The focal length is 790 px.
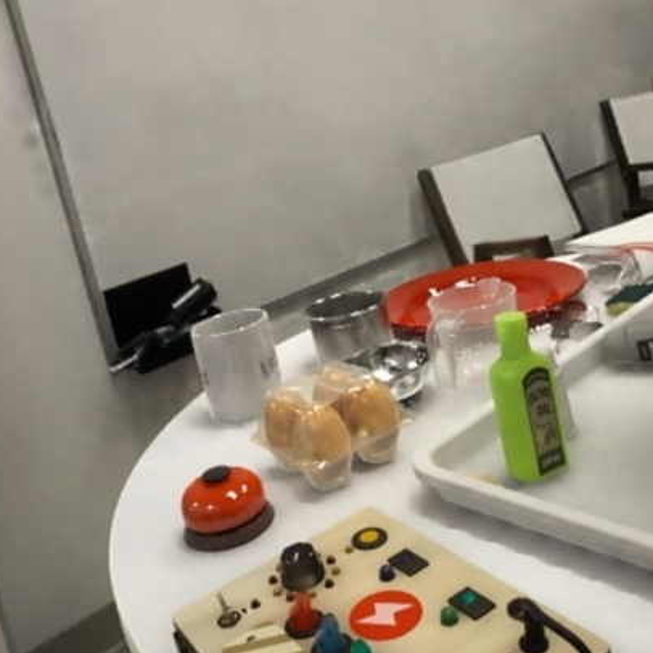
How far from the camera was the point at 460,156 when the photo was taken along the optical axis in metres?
2.248

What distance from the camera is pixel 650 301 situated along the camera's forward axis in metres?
0.803

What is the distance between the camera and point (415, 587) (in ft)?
1.524

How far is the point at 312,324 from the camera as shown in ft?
2.905

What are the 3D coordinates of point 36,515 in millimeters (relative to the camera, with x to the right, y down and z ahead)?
(-580, 369, 1611)

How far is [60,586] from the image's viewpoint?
1.660 m

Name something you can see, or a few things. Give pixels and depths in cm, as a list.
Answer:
- red striped white towel (648, 253): 94.2 cm
- white mug (237, 335): 78.4 cm
- armchair (497, 190): 217.7 cm
- green bottle (525, 444): 57.4 cm
- black cable (525, 605): 37.4 cm

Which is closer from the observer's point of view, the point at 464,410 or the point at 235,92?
the point at 464,410

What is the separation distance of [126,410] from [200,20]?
87.5 cm

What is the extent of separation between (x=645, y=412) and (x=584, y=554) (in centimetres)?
18.0

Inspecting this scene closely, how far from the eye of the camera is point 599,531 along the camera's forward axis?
18.78 inches

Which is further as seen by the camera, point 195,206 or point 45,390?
point 195,206

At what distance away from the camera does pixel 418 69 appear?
2.117 m

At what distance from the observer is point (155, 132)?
165.5 cm

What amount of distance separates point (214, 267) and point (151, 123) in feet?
1.161

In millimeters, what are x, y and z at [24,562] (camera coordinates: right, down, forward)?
(-598, 457, 1608)

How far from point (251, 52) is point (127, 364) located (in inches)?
30.24

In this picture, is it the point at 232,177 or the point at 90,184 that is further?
the point at 232,177
